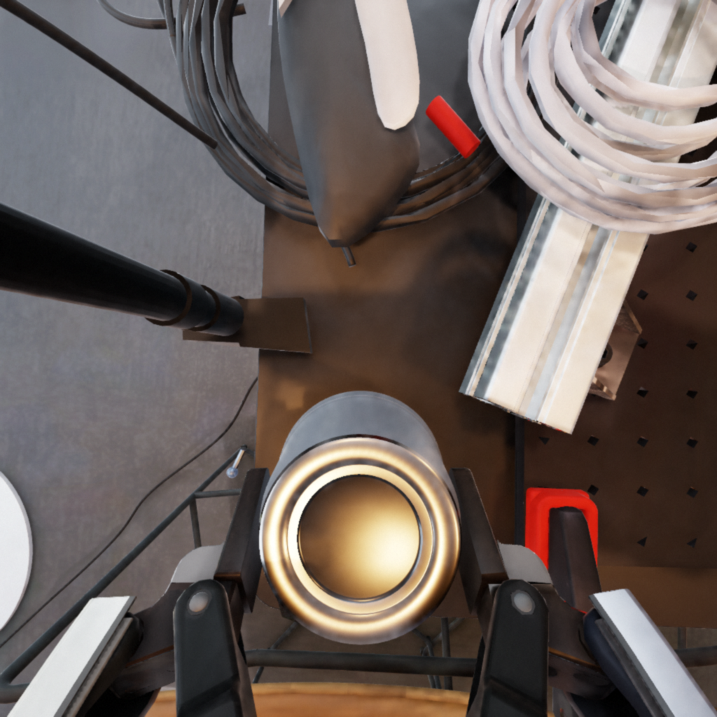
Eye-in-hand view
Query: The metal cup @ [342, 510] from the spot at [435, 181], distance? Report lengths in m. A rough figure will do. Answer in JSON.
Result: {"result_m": 0.16}
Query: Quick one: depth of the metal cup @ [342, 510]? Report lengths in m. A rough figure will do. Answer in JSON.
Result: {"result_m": 0.10}
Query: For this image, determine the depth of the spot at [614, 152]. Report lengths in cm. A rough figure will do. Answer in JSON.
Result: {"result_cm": 12}
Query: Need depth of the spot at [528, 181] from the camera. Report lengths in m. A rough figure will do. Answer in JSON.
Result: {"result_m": 0.14}
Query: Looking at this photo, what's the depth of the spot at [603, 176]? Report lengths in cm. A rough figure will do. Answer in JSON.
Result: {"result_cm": 12}
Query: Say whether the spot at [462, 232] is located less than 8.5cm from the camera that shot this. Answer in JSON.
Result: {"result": false}
